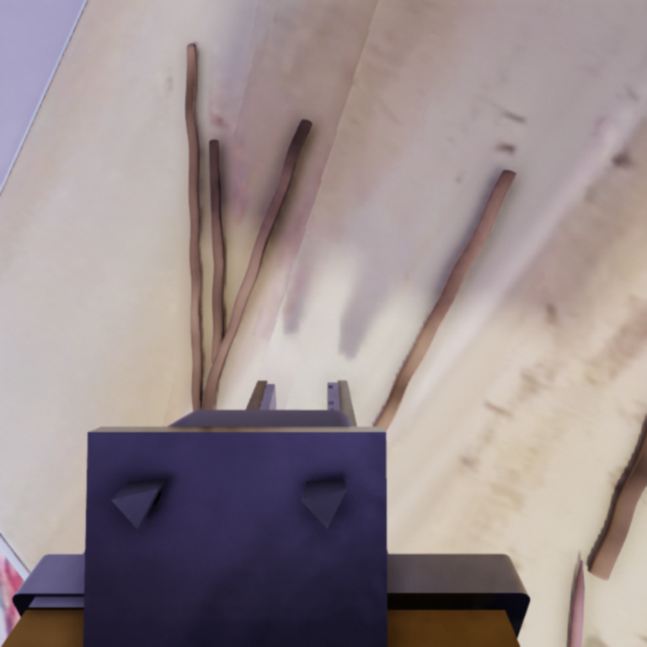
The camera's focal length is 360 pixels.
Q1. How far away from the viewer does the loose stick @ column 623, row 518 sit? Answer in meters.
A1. About 0.120 m.

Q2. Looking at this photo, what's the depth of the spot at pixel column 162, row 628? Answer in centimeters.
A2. That's 3.2 cm.

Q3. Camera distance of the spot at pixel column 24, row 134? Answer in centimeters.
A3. The depth is 22.8 cm.

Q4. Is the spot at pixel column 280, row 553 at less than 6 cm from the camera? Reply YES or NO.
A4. YES

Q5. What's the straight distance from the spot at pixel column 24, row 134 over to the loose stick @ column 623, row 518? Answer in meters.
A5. About 0.361 m apart.

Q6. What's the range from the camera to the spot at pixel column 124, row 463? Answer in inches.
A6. It's roughly 1.3 in from the lens.

